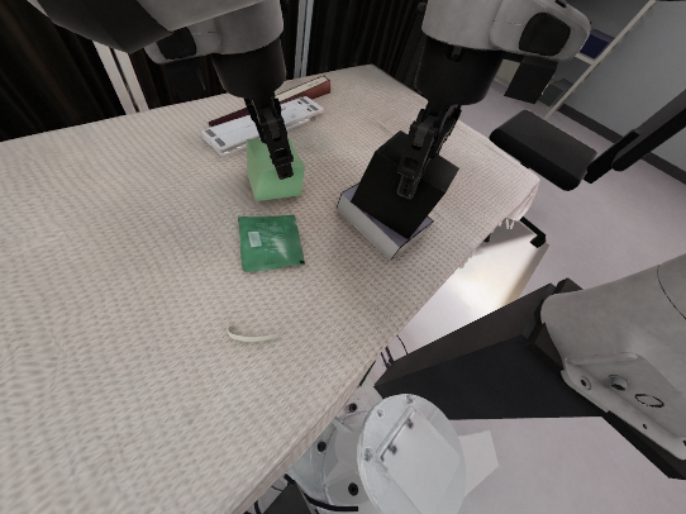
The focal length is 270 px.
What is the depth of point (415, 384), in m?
0.722
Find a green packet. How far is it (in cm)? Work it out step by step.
Location: (276, 233)
Edges: (240, 244), (299, 240)
Size in the image = √((299 - 240)² + (244 - 240)²) = 59 px
Real size ≈ 8.6 cm
Distance = focal length × real size / size in the image = 270 × 8.6 / 59 = 39.4 cm
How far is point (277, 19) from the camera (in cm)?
25.0
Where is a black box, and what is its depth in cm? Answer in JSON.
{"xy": [400, 218], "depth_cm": 38.3}
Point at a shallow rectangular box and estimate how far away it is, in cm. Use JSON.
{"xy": [391, 241], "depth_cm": 39.9}
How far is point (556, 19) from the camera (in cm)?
19.4
